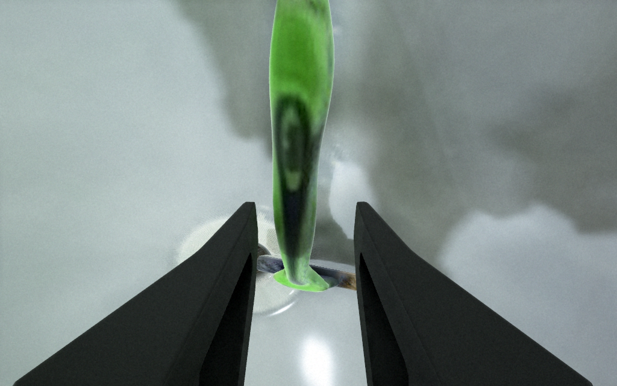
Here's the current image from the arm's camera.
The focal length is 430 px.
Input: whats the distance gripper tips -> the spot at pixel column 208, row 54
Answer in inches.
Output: about 2.1 inches
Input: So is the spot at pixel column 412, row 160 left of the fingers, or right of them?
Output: right
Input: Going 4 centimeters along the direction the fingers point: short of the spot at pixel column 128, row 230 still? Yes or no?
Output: no
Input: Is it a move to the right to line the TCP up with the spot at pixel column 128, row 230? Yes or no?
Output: no
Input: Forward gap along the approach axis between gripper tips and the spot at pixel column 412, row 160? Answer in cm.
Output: about 1.3 centimeters
